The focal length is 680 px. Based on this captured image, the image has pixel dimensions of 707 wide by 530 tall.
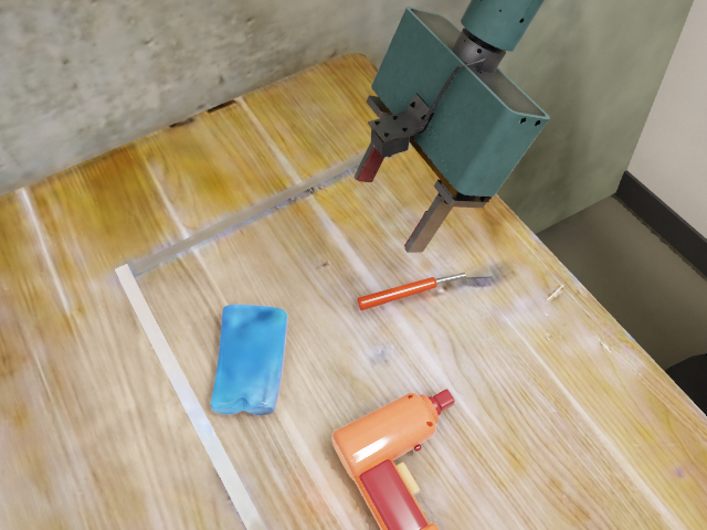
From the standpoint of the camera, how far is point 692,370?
144.4 centimetres

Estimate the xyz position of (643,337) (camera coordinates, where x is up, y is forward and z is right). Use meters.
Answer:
(-0.190, 1.783, 0.762)

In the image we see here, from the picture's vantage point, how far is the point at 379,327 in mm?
816

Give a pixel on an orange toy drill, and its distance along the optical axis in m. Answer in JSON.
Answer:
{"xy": [375, 456], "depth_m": 0.682}

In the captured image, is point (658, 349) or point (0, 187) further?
point (658, 349)

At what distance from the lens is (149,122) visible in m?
1.013

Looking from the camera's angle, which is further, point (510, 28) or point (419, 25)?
point (419, 25)

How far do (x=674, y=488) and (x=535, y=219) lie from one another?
1248mm

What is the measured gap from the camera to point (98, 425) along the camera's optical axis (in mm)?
761

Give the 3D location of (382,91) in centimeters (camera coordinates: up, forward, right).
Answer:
(14.7, 57.3, 2.5)

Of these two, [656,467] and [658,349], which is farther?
[658,349]

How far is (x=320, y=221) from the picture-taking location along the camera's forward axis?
0.912m

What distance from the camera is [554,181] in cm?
177.8

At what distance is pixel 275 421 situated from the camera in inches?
29.71

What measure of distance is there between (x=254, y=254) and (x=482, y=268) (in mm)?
293

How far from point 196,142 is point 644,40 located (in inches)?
42.30

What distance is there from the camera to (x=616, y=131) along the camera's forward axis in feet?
5.769

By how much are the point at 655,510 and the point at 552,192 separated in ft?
4.070
